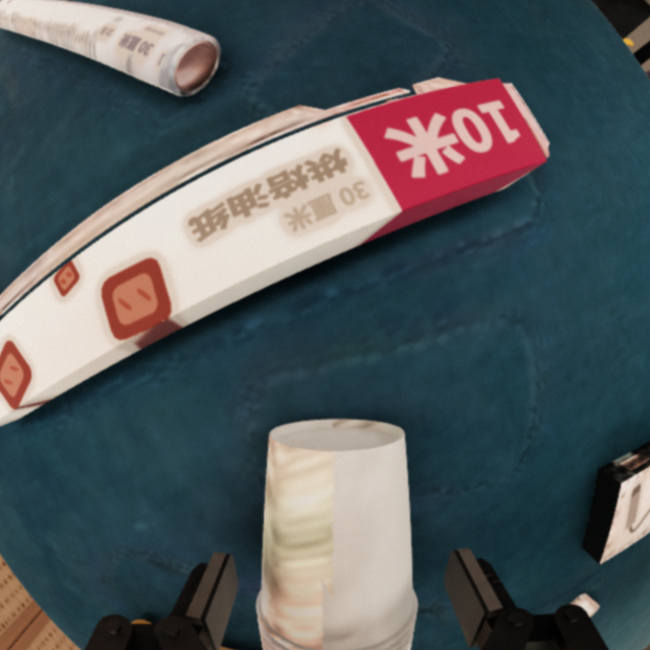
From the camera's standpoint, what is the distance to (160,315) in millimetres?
108

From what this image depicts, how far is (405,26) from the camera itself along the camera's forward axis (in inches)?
5.50

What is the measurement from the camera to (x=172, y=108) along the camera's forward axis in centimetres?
14.3

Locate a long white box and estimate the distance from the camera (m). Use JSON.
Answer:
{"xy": [439, 141], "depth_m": 0.104}

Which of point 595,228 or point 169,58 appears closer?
point 169,58

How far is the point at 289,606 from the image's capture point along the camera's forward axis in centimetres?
9.4

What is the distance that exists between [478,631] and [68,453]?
0.221 metres

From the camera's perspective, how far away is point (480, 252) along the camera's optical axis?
147 millimetres

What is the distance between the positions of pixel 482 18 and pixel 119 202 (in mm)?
236

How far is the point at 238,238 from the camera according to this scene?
0.349ft

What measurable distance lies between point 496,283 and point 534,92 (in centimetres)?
12.5

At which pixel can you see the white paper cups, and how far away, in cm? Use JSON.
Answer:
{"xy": [358, 589], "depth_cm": 9.1}

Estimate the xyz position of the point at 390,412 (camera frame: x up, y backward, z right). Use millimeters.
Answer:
(-40, -151, 30)

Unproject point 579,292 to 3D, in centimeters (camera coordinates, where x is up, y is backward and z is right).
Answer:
(1.8, -14.7, 13.7)

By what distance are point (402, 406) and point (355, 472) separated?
0.192 ft

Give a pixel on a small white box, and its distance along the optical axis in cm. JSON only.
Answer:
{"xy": [607, 532], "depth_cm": 13.2}

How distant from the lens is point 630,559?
159 mm

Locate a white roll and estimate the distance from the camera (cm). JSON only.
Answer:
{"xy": [137, 39], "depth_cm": 10.6}

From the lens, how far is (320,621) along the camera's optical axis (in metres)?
0.088

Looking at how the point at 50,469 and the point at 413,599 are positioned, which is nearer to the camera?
the point at 413,599
